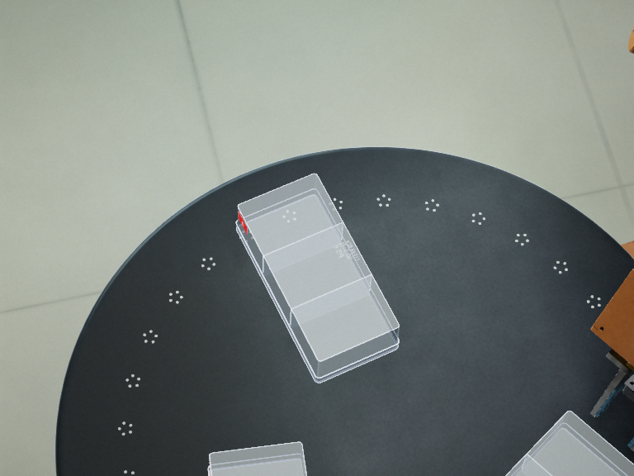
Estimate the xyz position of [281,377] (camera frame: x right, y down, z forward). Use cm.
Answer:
(-3.8, 14.9, 208.3)

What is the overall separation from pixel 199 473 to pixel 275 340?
0.171 metres

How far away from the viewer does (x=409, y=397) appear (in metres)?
2.076

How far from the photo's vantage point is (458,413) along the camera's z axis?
2.069 metres

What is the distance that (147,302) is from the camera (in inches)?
83.41

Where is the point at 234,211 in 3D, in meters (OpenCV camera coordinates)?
(-0.093, -0.029, 2.172)

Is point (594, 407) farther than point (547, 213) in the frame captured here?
No

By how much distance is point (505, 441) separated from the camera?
2.056 meters

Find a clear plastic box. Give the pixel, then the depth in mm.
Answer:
(362,324), 2055 mm

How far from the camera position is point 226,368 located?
82.12 inches

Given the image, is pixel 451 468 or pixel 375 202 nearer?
pixel 451 468

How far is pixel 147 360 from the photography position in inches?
82.20

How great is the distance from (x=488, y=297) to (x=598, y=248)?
0.456ft

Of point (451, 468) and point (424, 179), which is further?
point (424, 179)

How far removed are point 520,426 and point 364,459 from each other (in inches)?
6.72

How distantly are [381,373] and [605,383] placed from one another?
0.789ft

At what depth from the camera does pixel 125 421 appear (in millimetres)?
2056

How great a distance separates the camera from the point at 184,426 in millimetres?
2055
